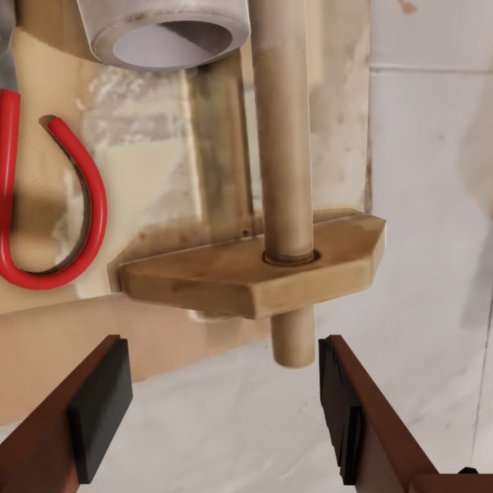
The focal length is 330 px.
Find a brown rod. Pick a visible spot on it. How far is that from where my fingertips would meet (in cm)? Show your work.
Where the fingertips would meet: pixel (224, 368), depth ≈ 12.2 cm
Brown rod: pixel (273, 38), depth ≈ 16.5 cm
Forward = object depth − fingertip depth = 16.5 − 12.2 = 4.3 cm
Right of the fingertips ≈ 2.1 cm
Down from the fingertips ≈ -15.0 cm
Distance = √(forward² + right² + down²) = √(4.3² + 2.1² + (-15.0)²) = 15.7 cm
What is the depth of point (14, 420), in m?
0.228
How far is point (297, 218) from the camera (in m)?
0.188
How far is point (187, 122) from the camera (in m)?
0.207
